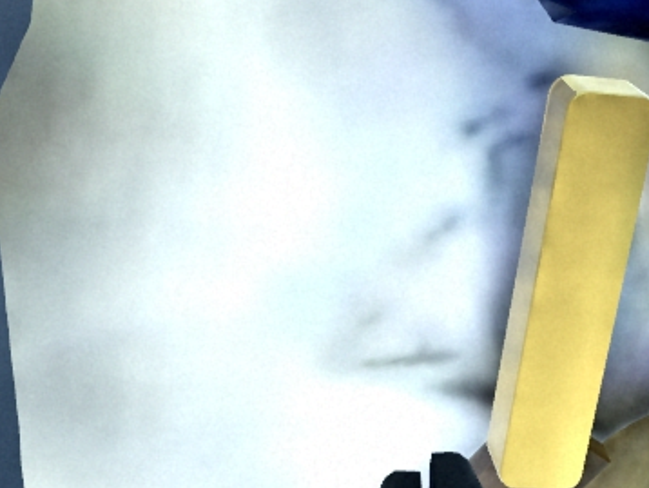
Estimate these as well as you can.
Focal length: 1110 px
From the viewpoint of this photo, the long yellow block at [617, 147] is 203 mm away.
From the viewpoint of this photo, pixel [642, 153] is 204 mm away.
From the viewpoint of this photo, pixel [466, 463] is 101 mm away.
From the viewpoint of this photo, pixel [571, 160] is 203 mm away.
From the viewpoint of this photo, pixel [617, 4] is 184 mm away.
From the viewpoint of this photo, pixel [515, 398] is 222 mm away.
